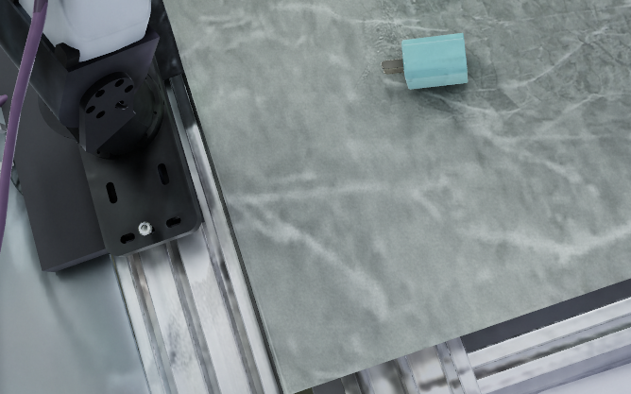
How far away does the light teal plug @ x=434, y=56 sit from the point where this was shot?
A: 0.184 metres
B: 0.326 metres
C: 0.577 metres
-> C: 0.577 metres
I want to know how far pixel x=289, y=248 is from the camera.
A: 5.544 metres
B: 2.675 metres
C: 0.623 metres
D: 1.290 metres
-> C: 0.623 metres
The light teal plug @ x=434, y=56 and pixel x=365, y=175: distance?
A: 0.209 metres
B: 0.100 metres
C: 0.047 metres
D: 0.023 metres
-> B: 0.100 metres
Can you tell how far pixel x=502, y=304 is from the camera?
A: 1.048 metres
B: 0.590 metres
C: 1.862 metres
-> B: 0.590 metres
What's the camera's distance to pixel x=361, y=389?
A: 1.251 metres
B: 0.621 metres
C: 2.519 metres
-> B: 0.621 metres
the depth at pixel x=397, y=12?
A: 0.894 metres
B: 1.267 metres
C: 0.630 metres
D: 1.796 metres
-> C: 0.630 metres
